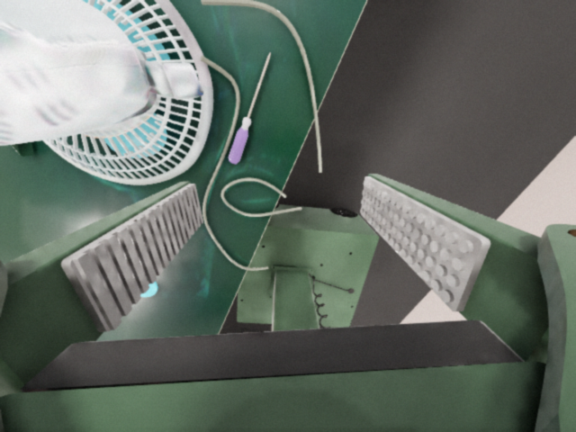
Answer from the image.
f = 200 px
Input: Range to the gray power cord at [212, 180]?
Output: 0.30 meters
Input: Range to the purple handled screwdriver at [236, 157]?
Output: 0.28 meters
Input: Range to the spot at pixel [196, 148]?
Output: 0.26 meters
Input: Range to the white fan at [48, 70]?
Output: 0.12 meters
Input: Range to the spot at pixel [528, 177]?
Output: 1.10 meters
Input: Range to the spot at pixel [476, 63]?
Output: 0.89 meters
